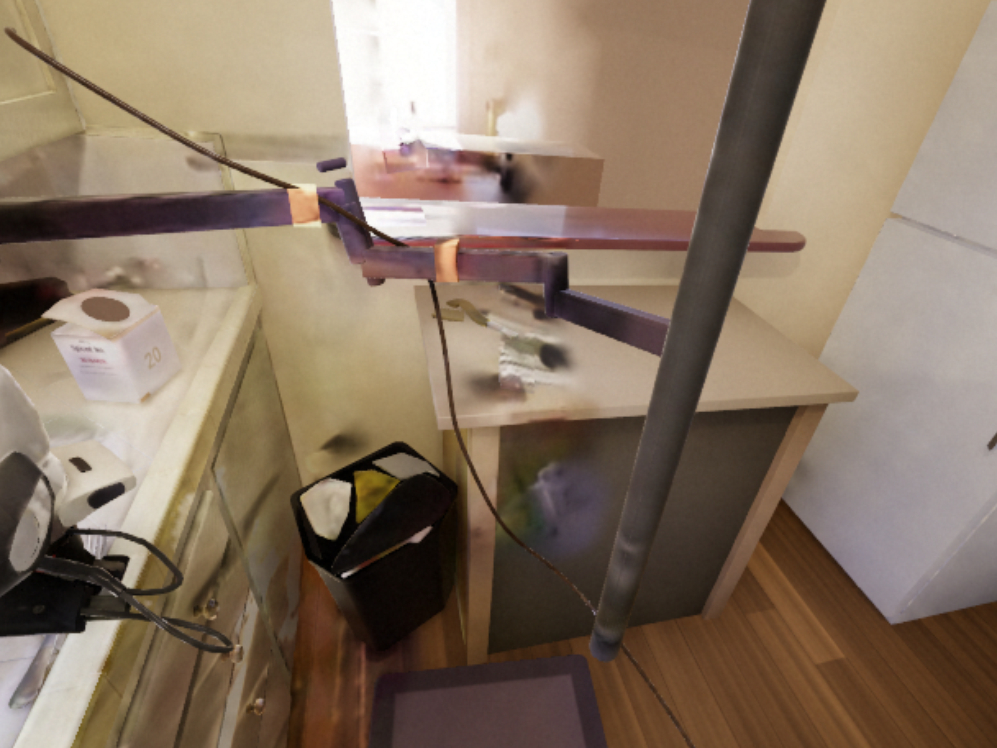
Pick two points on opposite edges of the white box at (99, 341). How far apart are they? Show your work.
Real size ≈ 17.3 cm
Endpoints: (73, 378), (134, 293)
Size in the image = √((134 − 73)² + (378 − 293)²) = 105 px
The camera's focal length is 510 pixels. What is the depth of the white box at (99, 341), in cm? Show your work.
Distance = focal length × real size / size in the image = 510 × 17.3 / 105 = 84.0 cm
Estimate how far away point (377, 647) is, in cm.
148.5
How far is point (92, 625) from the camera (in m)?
0.568
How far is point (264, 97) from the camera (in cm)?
109.3
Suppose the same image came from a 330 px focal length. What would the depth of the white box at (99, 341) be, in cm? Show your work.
Distance = focal length × real size / size in the image = 330 × 17.3 / 105 = 54.4 cm
